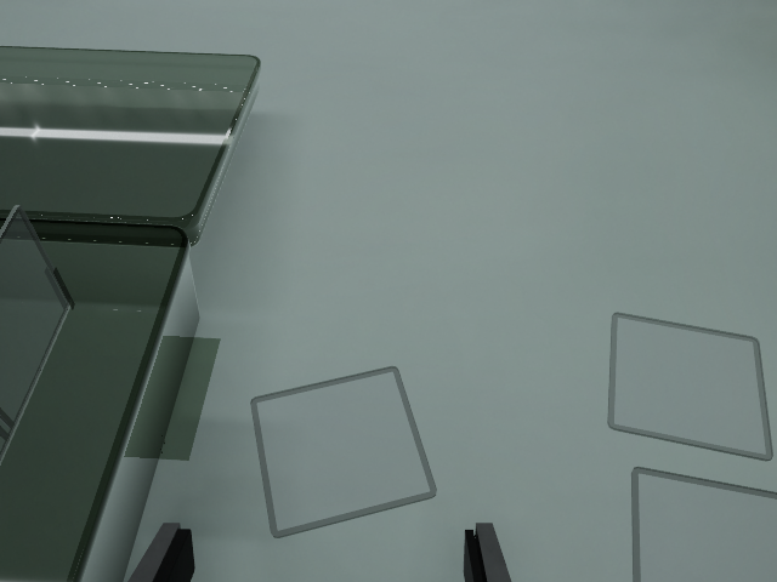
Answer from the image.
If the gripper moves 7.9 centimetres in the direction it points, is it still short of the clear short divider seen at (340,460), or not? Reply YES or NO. NO.
